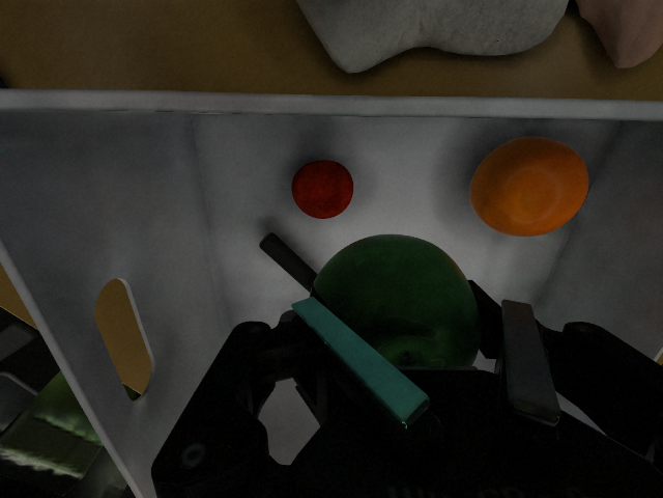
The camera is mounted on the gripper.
Seen from the gripper's frame, the fingertips reach the red tomato by moving 0.045m to the left, 0.052m up and 0.072m forward.
Your fingertips get to the orange fruit if you move the hand 0.099m to the right, 0.057m up and 0.056m forward.
